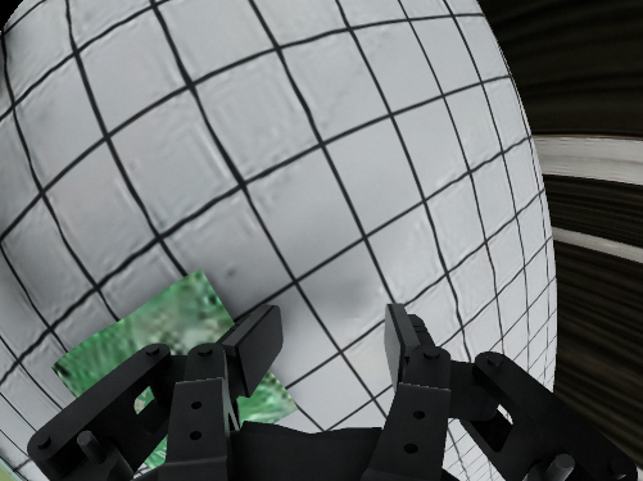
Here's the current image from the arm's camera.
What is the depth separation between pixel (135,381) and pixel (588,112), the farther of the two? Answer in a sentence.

With pixel (135,381) set to zero depth, pixel (588,112) sits at 0.162m.

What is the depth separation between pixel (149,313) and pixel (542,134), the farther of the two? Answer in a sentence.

With pixel (149,313) set to zero depth, pixel (542,134) sits at 0.200m.

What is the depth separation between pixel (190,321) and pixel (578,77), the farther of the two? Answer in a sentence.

With pixel (190,321) set to zero depth, pixel (578,77) sits at 0.111m.

